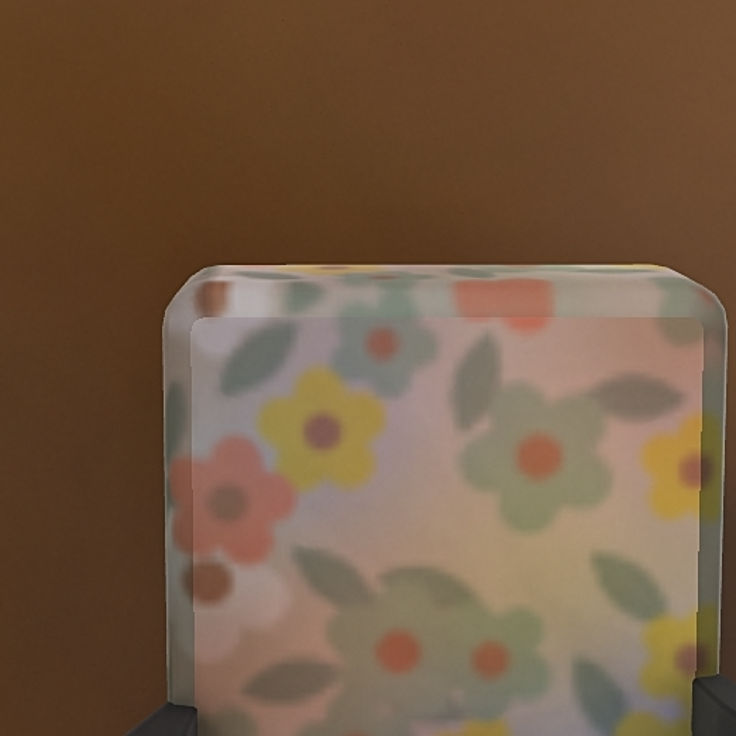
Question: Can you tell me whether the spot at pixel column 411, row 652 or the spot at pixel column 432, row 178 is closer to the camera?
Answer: the spot at pixel column 411, row 652

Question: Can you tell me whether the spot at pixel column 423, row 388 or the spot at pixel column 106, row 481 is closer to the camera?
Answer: the spot at pixel column 423, row 388

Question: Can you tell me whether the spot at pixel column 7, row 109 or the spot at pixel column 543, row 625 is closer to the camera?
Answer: the spot at pixel column 543, row 625

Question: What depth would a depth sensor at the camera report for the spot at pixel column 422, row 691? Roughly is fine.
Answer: 15 centimetres

